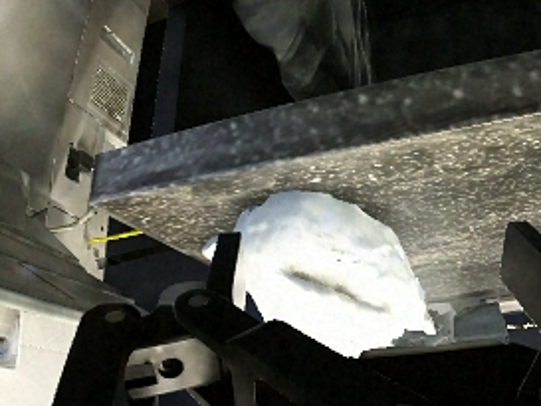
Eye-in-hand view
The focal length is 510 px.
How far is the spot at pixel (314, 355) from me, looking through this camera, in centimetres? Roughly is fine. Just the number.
9
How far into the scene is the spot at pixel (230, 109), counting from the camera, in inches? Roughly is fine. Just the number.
17
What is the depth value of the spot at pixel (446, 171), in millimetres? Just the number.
255
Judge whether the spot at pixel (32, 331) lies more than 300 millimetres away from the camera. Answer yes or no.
yes
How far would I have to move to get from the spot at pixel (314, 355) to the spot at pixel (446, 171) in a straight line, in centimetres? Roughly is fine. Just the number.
19
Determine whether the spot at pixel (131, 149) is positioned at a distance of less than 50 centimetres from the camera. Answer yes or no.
yes
